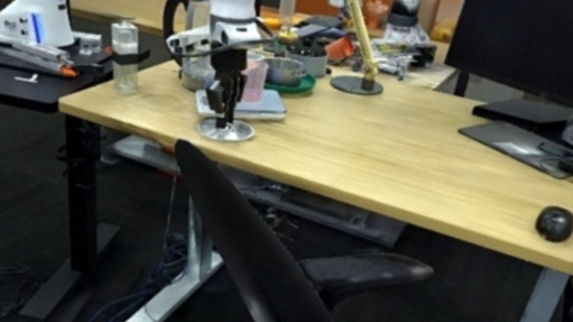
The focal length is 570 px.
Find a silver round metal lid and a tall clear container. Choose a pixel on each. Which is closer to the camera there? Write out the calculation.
Silver round metal lid: pixel (233, 136), depth ~ 118.0 cm
Tall clear container: pixel (126, 83), depth ~ 133.2 cm
Comparison: 118.0 < 133.2
Closer: silver round metal lid
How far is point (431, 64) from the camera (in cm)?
215.2
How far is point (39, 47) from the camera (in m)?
1.487
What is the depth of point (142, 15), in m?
2.446
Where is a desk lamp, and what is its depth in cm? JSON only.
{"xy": [356, 84], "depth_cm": 157.1}
